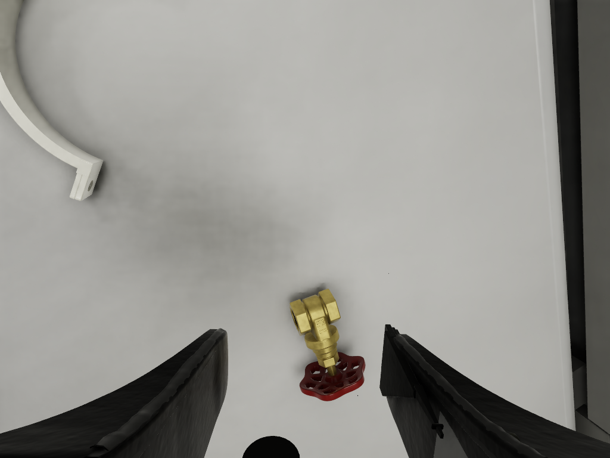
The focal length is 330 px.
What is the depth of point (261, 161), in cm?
21.4
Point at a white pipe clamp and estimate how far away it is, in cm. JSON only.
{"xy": [18, 93], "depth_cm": 15.8}
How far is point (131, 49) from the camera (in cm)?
17.6
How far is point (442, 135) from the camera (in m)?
0.25
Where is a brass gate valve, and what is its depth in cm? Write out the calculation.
Pixel: (336, 380)
Opposite edges: (304, 298), (340, 397)
Apparent span = √((340 - 304)² + (397 - 298)²) = 105 px
Real span ≈ 7.0 cm
Distance = focal length · real span / apparent span = 330 · 7.0 / 105 = 22.0 cm
